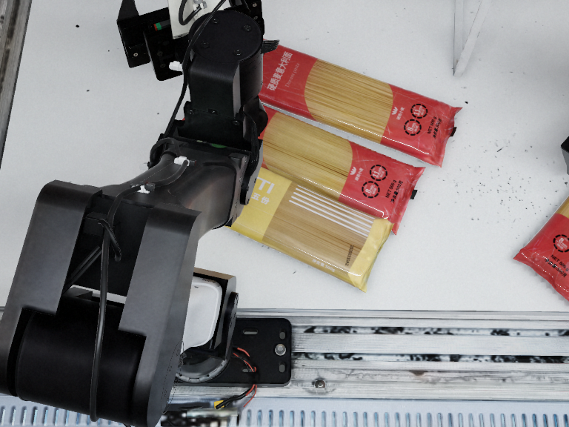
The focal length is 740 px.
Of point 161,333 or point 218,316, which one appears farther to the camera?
point 218,316

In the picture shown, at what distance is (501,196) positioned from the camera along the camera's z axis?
34.61 inches

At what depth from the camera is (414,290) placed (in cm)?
82.9

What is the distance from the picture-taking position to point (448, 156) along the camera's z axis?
90.1cm

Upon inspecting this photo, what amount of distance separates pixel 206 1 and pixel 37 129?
34.4 cm

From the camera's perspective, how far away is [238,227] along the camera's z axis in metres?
0.841

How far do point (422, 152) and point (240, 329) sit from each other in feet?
0.992

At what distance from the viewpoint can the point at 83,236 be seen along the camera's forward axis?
0.432 m

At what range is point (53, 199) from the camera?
41.6 centimetres

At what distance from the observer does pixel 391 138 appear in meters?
0.885

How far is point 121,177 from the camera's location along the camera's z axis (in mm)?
885

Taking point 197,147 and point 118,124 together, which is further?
point 118,124

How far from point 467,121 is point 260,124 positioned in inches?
13.70

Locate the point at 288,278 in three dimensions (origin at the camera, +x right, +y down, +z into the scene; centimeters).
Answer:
(0.5, 7.3, 83.4)

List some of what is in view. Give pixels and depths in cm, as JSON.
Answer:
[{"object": "yellow pasta bag", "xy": [293, 226], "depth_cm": 83.3}]

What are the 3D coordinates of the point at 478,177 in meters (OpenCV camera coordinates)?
(0.233, -0.043, 0.889)

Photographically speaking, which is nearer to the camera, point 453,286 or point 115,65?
point 453,286

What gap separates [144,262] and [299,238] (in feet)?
1.418
